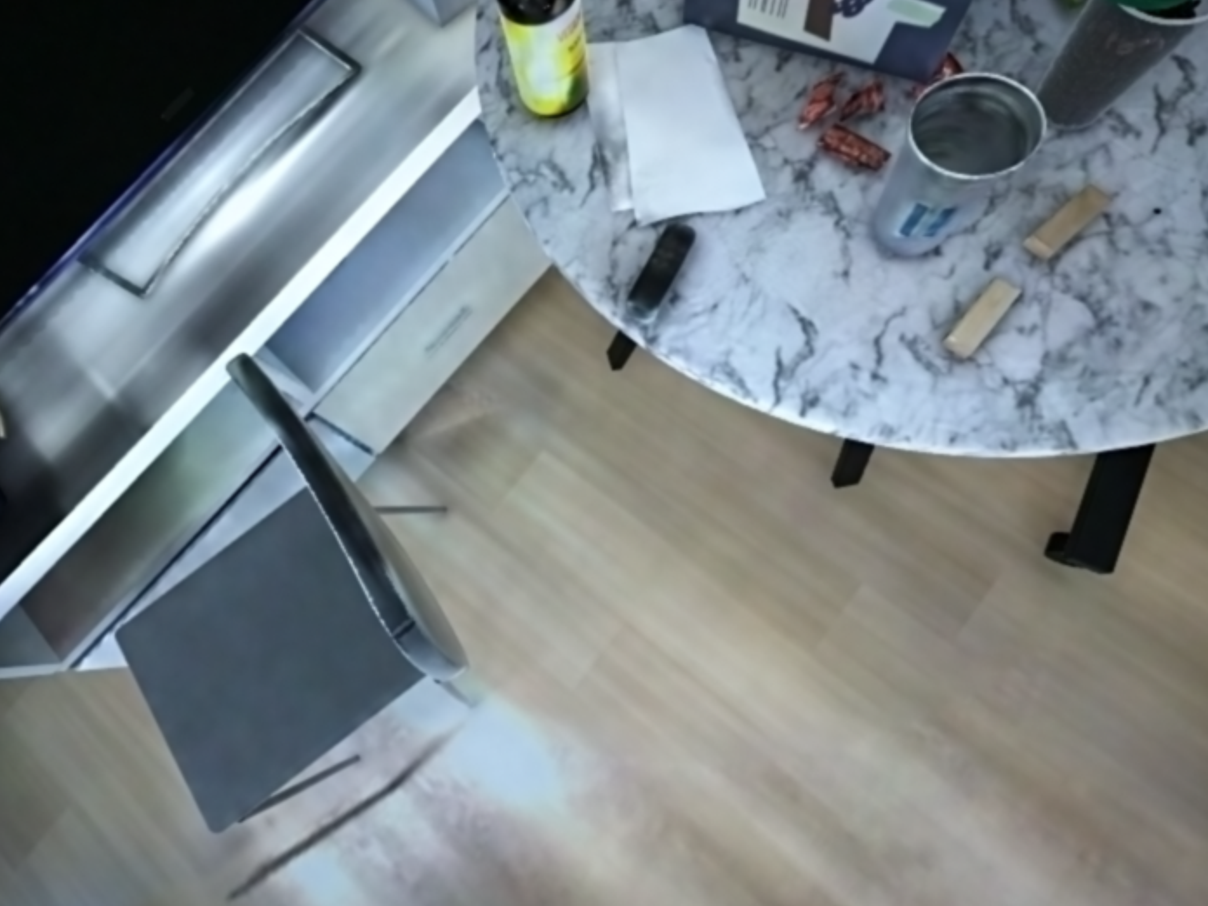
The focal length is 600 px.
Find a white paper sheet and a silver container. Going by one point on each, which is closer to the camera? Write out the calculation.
White paper sheet: pixel (675, 157), depth ≈ 62.5 cm
Silver container: pixel (970, 136), depth ≈ 51.1 cm
Compare the depths: 51.1 < 62.5
Closer: silver container
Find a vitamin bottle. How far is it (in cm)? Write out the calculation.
Pixel: (530, 30)
Opposite edges: (511, 55), (585, 44)
Span in pixels = √((585 − 511)² + (55 − 44)²) = 75 px
True span ≈ 7.5 cm
Distance from the camera = focal length × true span / span in pixels = 600 × 7.5 / 75 = 60.0 cm
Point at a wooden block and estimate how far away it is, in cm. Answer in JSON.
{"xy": [1075, 218], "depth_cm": 54.5}
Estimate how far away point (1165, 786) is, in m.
1.074
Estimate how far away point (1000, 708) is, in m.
1.134
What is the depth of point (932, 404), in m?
0.541
